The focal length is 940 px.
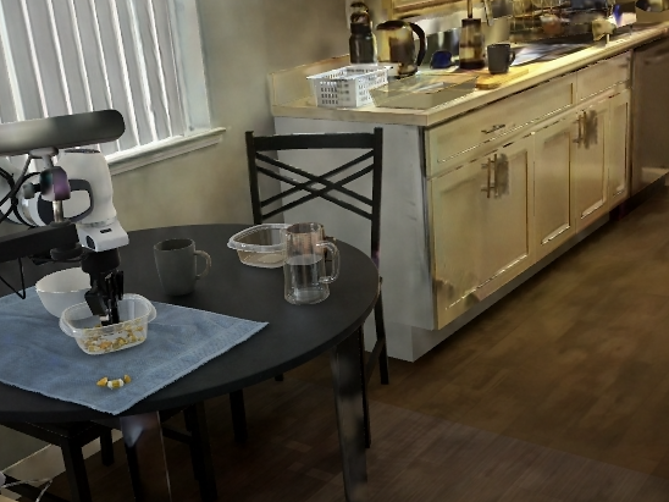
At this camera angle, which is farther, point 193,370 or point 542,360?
point 542,360

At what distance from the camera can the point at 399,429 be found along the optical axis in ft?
9.532

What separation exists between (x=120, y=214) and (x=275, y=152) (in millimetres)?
738

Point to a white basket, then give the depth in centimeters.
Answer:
[333,93], 320.9 centimeters

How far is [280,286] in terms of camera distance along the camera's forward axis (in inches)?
80.93

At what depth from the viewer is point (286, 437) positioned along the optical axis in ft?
9.562

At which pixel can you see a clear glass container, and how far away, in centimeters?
(299, 286), 192.6 centimeters

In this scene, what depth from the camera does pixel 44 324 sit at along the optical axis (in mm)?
1943

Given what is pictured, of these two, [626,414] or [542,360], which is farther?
[542,360]

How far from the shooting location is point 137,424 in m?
1.627

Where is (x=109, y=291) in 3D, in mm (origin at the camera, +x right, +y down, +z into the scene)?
(-432, 77, 1809)

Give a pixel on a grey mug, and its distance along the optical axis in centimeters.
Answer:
[183, 260], 202.3 centimeters

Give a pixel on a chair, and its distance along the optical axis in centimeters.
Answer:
(280, 144), 304.6 centimeters

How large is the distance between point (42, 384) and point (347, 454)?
91.8 centimetres

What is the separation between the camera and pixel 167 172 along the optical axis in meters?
3.025

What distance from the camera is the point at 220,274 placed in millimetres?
2166

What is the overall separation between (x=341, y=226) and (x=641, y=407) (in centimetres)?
118.0

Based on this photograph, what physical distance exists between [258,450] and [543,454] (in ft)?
2.788

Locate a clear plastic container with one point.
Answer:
(104, 341)

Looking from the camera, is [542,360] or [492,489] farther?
[542,360]

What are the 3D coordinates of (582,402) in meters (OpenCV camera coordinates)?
(0.785, 0.478, 2.966)

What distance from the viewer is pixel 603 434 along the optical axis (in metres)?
2.774
